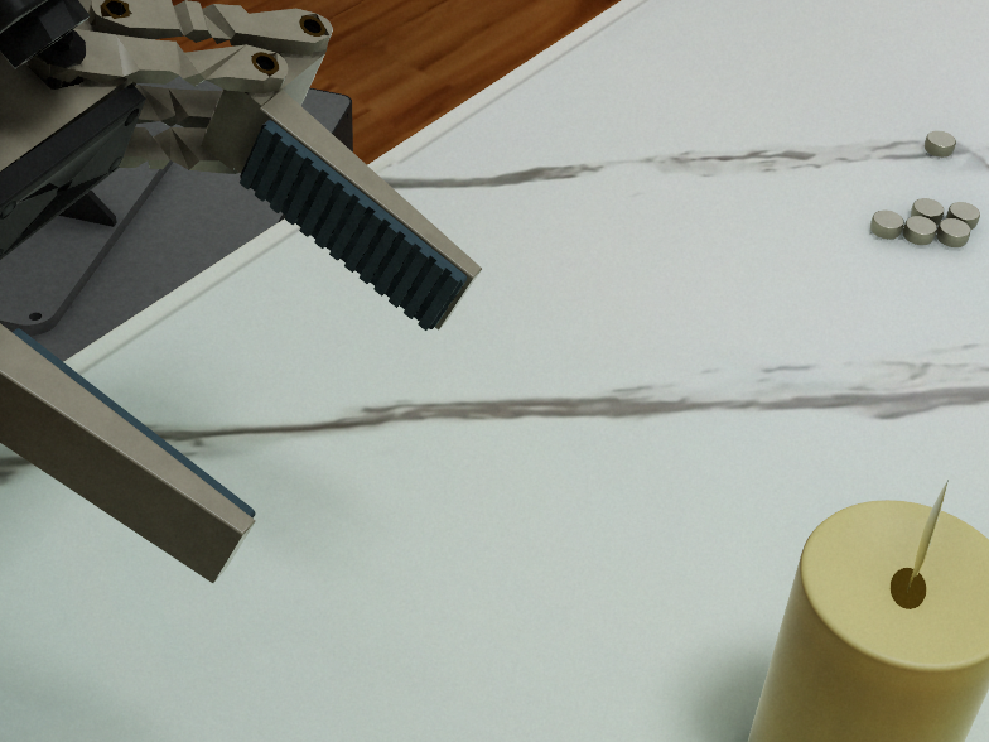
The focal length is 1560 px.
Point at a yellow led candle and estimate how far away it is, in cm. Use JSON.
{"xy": [860, 597], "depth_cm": 33.9}
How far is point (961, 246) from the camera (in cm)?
55.0
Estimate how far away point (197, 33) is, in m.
0.329
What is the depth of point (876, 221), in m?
0.548
